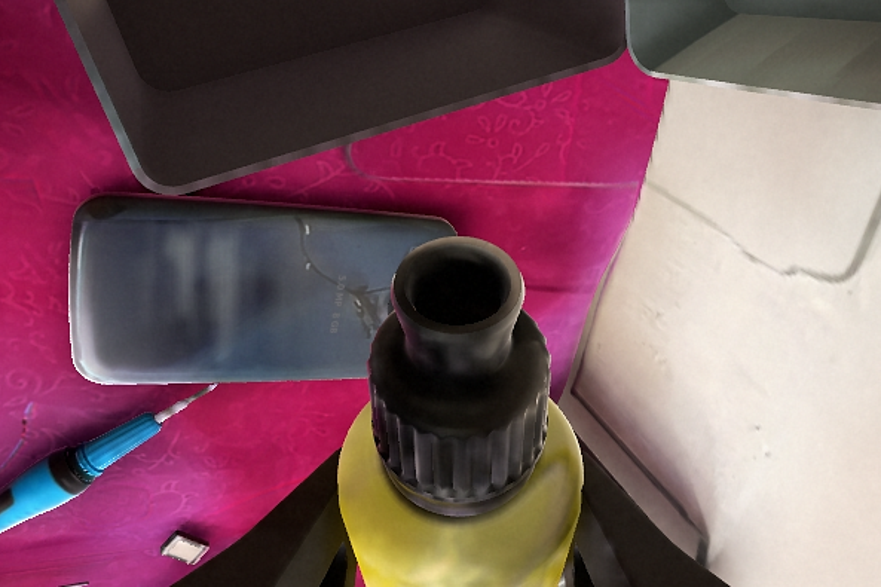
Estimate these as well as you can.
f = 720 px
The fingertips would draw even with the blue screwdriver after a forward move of 3 in.
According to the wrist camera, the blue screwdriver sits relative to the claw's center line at 3 in down.
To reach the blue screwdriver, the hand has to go left.
